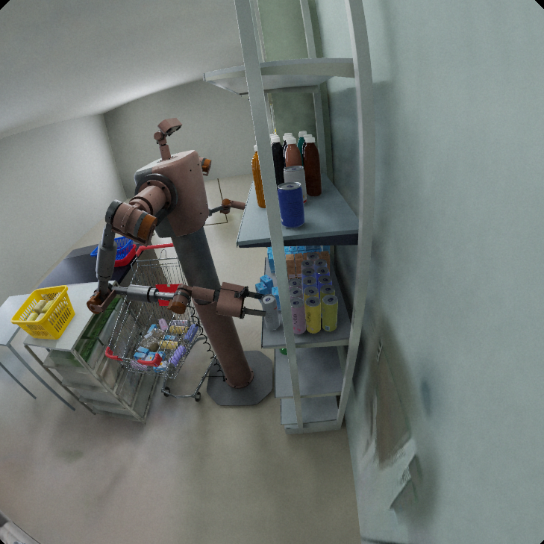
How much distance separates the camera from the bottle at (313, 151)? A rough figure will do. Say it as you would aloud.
thirty-one inches
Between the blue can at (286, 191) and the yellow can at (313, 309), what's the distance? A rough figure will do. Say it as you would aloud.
sixteen inches
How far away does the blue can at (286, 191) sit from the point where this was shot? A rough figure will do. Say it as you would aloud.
twenty-five inches
